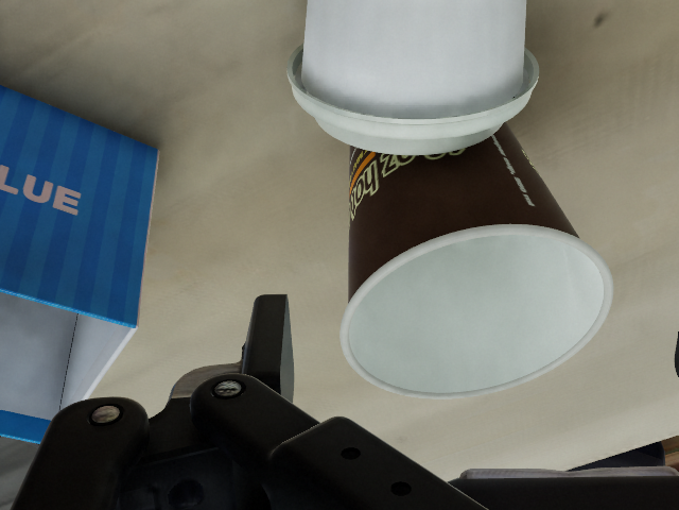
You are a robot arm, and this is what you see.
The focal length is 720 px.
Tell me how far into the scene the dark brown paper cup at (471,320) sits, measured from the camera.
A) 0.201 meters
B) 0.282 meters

B

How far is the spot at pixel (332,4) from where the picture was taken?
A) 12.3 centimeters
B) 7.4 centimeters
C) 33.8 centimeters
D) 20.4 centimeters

D

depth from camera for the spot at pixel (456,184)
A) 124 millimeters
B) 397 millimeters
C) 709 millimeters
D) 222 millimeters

D

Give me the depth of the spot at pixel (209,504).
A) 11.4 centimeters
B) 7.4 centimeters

A

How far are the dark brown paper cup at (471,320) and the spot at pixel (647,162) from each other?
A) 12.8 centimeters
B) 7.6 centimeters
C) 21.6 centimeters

A

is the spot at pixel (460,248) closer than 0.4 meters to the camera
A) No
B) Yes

B

